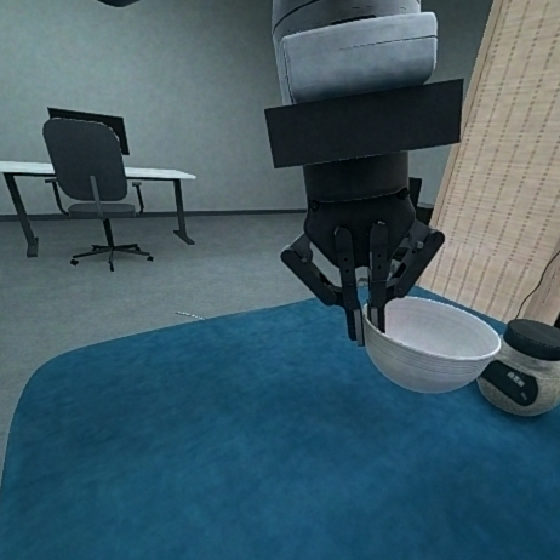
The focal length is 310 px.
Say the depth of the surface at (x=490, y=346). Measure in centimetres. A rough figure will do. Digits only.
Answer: 24
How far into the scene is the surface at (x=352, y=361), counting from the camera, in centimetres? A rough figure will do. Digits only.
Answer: 42
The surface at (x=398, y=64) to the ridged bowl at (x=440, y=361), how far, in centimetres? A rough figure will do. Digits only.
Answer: 18
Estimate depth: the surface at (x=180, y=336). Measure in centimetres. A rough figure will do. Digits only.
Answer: 48
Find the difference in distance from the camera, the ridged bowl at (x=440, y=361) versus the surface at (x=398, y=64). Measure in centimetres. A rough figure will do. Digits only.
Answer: 7
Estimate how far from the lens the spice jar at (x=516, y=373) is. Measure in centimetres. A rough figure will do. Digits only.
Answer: 30
